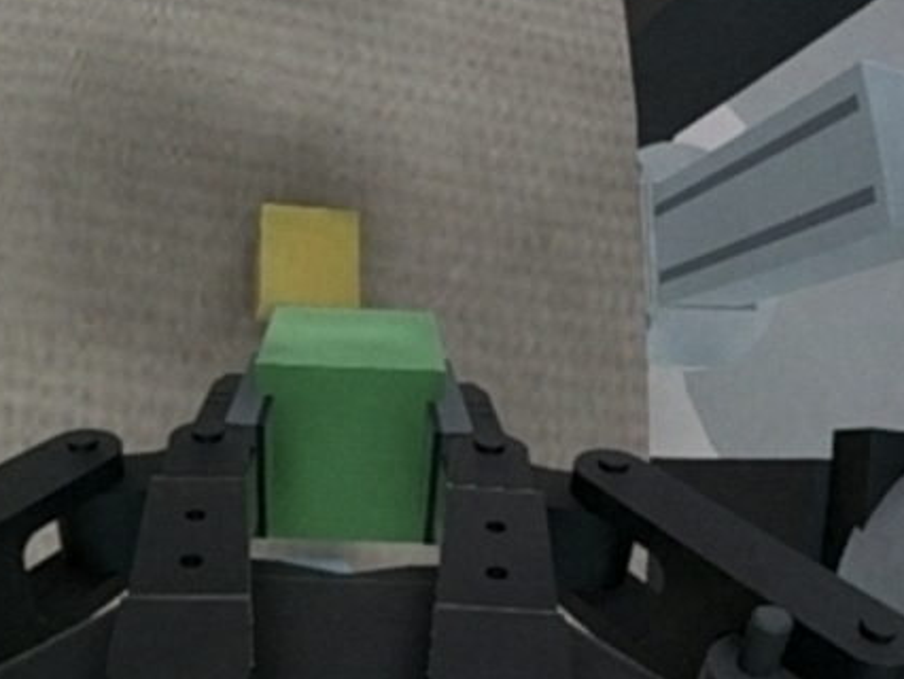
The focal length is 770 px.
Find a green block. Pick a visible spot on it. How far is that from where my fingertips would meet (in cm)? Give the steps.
Where the fingertips would meet: at (349, 412), depth ≈ 15.2 cm
Green block: at (374, 370), depth ≈ 13.1 cm
Ahead = object depth - fingertip depth = 13.1 - 15.2 = -2.1 cm
Right of the fingertips ≈ 0.5 cm
Down from the fingertips ≈ -1.1 cm
Total distance = √(ahead² + right² + down²) = √((-2.1)² + 0.5² + (-1.1)²) = 2.4 cm
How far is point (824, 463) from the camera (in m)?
0.332
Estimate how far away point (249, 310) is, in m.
0.291
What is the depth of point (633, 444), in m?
0.311
